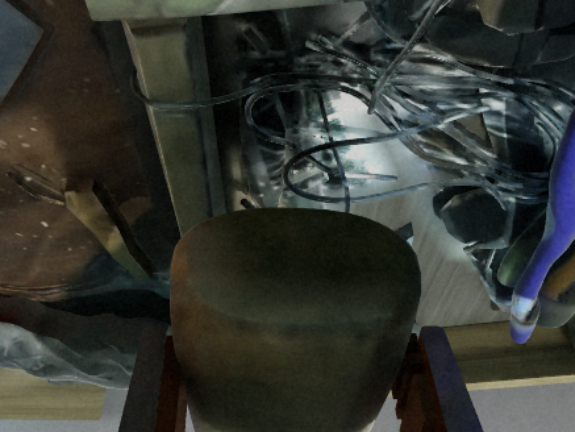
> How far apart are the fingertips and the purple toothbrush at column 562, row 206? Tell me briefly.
The purple toothbrush at column 562, row 206 lies roughly 0.082 m from the fingertips.
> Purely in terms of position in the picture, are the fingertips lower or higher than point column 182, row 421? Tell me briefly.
The fingertips are higher in the picture.
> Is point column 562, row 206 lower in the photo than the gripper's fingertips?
No.
